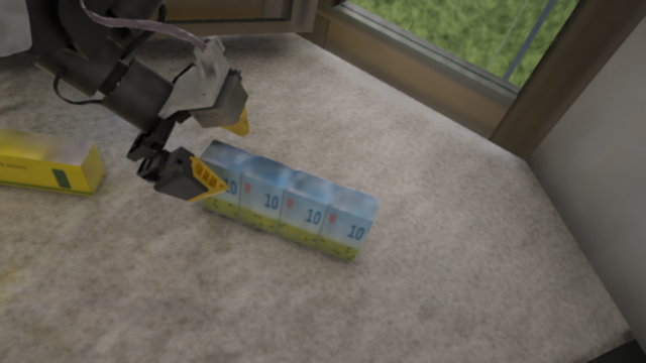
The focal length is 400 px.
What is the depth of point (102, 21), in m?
0.28
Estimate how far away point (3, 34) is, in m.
0.25
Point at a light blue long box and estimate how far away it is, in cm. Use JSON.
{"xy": [306, 205], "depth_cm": 44.0}
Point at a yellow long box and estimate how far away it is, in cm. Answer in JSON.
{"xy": [57, 171], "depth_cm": 45.5}
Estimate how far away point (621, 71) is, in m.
0.53
